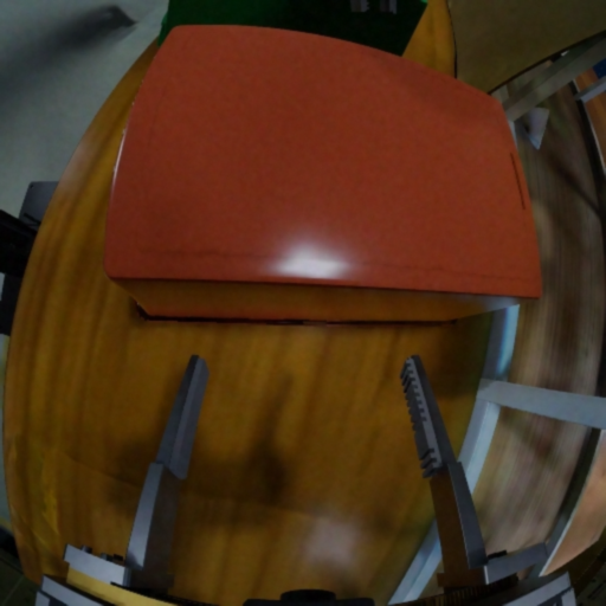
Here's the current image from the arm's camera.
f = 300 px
the red plastic bin at column 361, row 219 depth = 0.145 m
the spot at column 446, row 367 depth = 0.302 m
the spot at column 268, row 107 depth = 0.140 m
the spot at column 162, row 236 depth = 0.124 m
